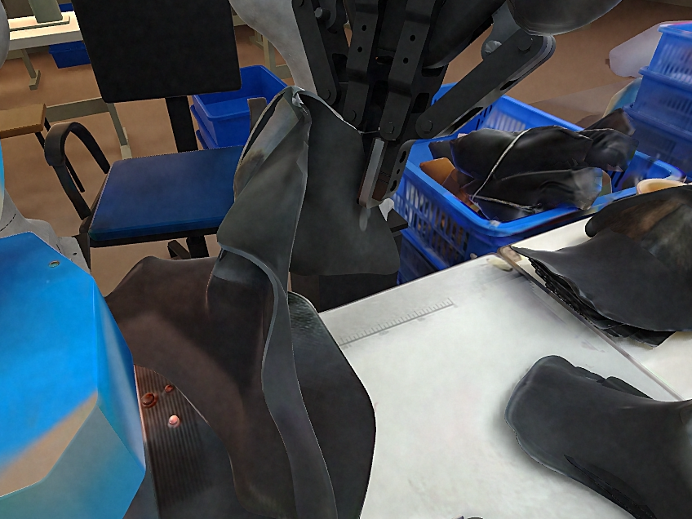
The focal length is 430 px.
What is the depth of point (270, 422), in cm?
15.8
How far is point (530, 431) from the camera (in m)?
0.379
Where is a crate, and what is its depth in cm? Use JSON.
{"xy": [683, 108], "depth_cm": 143.5}
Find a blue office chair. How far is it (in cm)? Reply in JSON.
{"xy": [180, 186], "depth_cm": 117.8}
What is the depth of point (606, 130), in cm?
71.6
